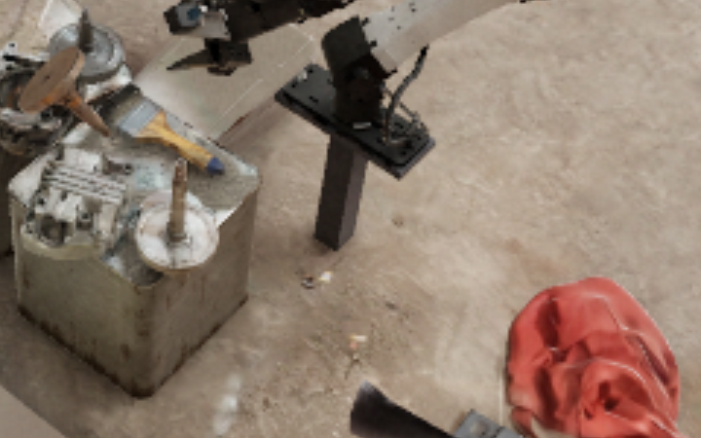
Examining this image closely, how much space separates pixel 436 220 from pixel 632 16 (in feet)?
1.883

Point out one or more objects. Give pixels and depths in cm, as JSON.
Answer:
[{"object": "red cloth", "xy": [608, 398], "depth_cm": 213.3}, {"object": "brown crankshaft", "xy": [39, 89], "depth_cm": 193.3}]

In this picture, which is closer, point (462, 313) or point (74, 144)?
point (74, 144)

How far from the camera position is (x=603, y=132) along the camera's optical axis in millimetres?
2510

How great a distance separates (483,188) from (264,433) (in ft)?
1.800

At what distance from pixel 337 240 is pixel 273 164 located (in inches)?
7.21

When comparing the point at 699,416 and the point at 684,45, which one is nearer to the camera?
the point at 699,416

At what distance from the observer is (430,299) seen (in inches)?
89.49

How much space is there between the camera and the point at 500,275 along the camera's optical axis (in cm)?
231.4

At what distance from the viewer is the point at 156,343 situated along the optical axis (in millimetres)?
2026

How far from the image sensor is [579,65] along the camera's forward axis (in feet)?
8.516

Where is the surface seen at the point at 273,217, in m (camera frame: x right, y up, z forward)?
(-0.113, 0.002, 2.330)

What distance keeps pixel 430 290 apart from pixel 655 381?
333 millimetres

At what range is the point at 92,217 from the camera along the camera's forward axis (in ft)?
6.283

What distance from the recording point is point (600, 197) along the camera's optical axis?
2.428 metres

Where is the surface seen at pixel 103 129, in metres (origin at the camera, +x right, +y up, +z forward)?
(-0.309, 0.112, 1.981)

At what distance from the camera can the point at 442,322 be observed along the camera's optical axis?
88.60 inches

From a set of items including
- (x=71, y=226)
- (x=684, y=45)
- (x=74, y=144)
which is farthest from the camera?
(x=684, y=45)
